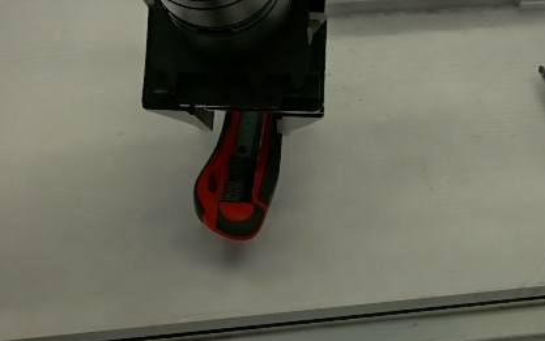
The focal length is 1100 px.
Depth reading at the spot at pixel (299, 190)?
approximately 0.619 metres
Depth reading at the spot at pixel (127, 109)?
approximately 0.675 metres
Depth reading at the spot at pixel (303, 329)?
approximately 0.561 metres
